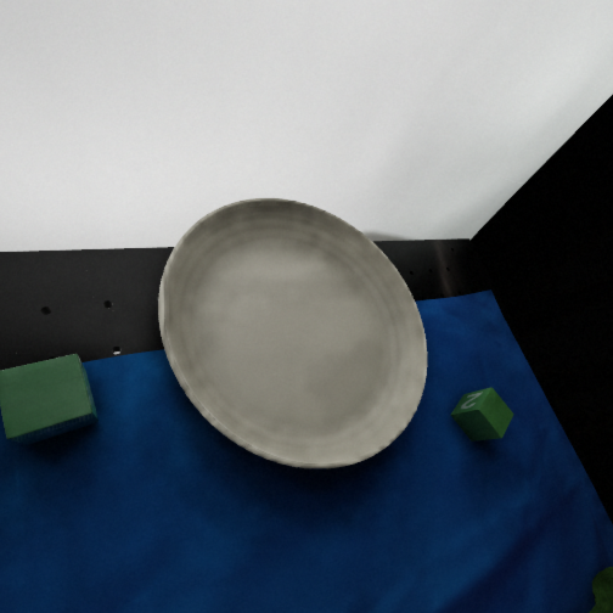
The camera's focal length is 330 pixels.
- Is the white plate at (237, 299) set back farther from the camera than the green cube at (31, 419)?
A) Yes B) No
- A
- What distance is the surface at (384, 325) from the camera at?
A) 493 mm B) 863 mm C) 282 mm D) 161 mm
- C
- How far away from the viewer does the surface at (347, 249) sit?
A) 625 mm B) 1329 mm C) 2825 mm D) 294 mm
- D
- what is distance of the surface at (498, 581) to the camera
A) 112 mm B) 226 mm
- B
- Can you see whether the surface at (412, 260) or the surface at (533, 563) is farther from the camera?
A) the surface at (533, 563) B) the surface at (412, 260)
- B
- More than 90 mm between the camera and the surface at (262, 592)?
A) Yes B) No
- A
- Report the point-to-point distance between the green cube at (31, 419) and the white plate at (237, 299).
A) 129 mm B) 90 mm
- A
